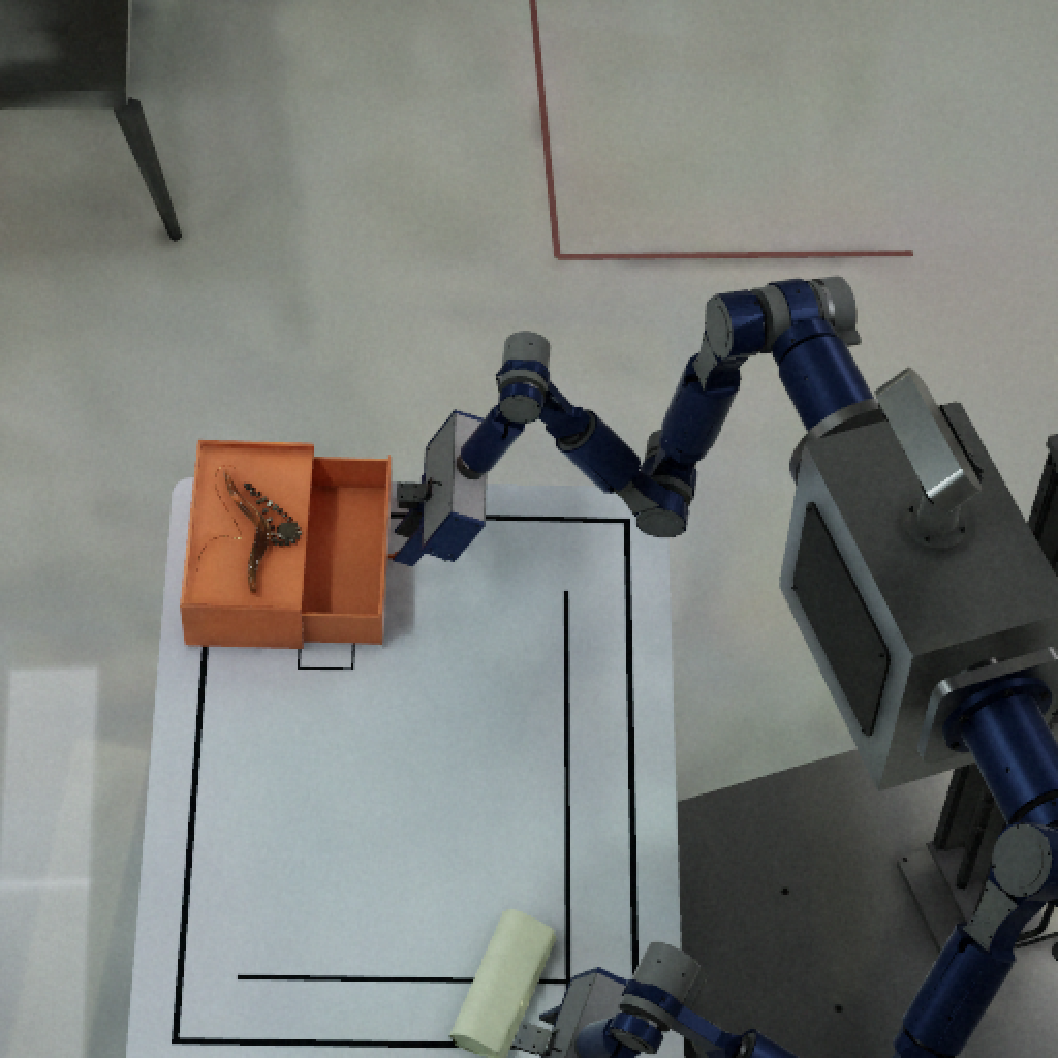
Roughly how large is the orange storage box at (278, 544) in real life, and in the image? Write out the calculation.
True span: about 25.2 cm
Opposite edges: (186, 542), (388, 548)
Span in the image = sqrt((388 - 186)^2 + (548 - 542)^2) = 202 px
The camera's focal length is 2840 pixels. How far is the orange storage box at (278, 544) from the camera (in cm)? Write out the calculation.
Depth = focal length * true span / span in the image = 2840 * 25.2 / 202 = 354.3 cm
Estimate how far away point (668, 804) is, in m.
3.284
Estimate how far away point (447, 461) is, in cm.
329.2
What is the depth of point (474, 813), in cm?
327.0
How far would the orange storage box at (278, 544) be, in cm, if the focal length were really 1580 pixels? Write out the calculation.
Depth = focal length * true span / span in the image = 1580 * 25.2 / 202 = 197.1 cm
